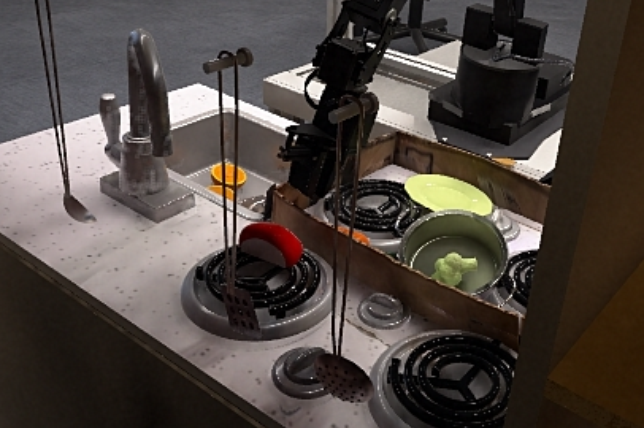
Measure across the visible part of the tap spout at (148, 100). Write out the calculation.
Physical size ≈ 10.7 cm
Edges: (143, 30), (152, 155)
Size in pixels = √((152 − 143)² + (155 − 30)²) = 125 px
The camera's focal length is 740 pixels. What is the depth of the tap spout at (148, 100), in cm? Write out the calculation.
Distance = focal length × physical size ÷ size in pixels = 740 × 10.7 ÷ 125 = 63.3 cm
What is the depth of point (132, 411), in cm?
62.1
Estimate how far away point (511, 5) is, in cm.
83.2
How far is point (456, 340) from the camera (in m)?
0.565
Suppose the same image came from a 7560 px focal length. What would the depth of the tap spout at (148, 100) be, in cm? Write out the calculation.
Distance = focal length × physical size ÷ size in pixels = 7560 × 10.7 ÷ 125 = 647.1 cm
